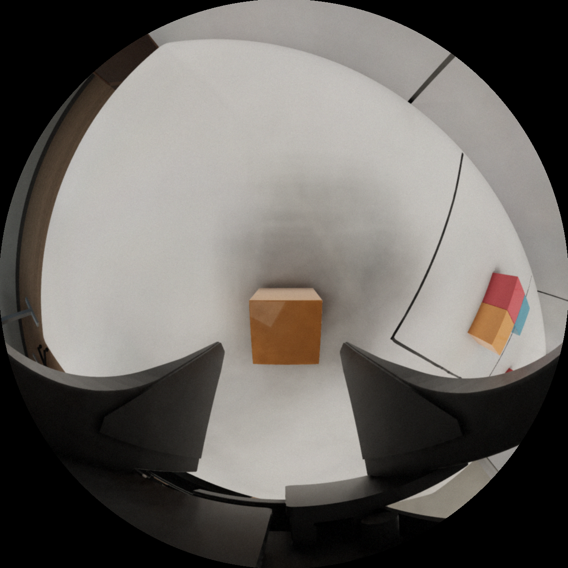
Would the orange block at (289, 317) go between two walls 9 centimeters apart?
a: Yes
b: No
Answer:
a
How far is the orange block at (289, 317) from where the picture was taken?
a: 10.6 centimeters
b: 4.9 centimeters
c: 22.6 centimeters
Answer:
a
